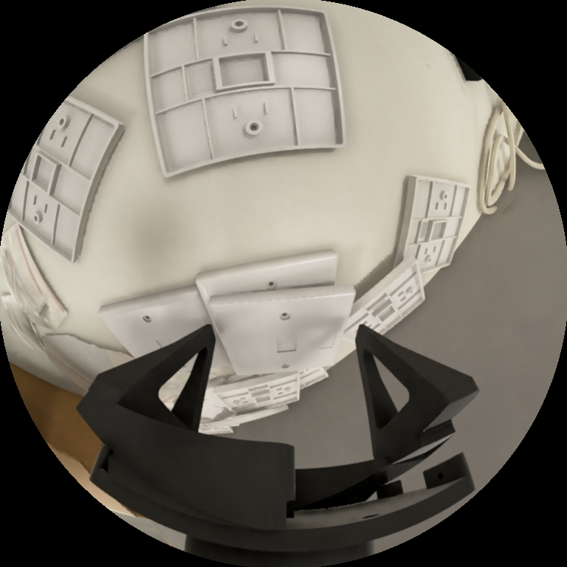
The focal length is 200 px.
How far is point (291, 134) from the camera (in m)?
0.075
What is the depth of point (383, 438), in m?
0.064
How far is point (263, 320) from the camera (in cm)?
11.6
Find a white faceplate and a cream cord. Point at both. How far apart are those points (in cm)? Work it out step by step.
White faceplate: at (304, 329), depth ≈ 12.7 cm
Cream cord: at (492, 210), depth ≈ 12.7 cm
Offset in the image plane ≈ 26.3 cm
Depth offset = 12.7 - 12.7 = 0.0 cm
Distance = √(offset in the image plane² + depth offset²) = √(26.3² + 0.0²) = 26.3 cm
